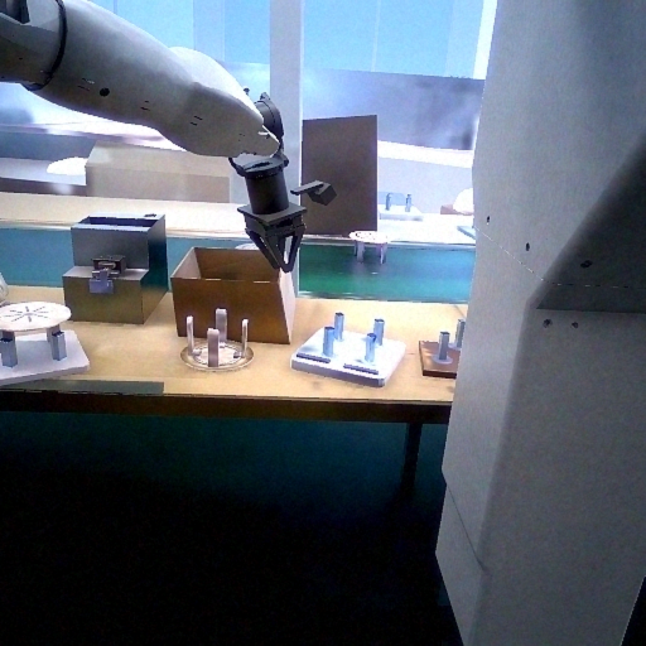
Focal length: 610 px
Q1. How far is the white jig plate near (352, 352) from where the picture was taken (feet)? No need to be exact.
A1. Approx. 3ft.

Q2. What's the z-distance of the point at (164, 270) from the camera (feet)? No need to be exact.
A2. Approx. 4ft.

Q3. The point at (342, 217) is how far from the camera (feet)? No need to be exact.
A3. Approx. 5ft.

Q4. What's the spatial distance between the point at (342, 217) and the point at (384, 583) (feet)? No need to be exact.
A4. Approx. 3ft.

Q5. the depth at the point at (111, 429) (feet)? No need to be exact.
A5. Approx. 7ft.

